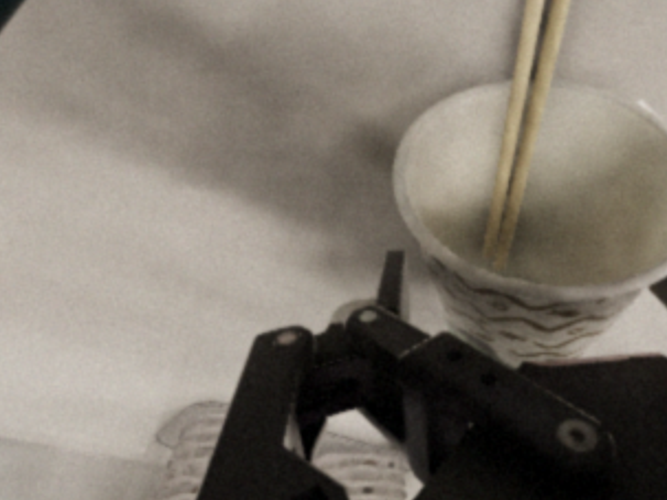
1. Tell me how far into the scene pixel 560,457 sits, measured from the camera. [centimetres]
Maybe 6.3 cm.
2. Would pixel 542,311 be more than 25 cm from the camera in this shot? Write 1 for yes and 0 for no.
0
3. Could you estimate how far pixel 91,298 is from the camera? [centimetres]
26.4 cm from the camera.
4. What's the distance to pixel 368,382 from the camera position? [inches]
4.5 in or so.
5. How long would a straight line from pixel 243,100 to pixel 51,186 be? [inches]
About 3.5 in, straight-line.
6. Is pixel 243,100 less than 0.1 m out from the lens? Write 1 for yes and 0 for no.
0
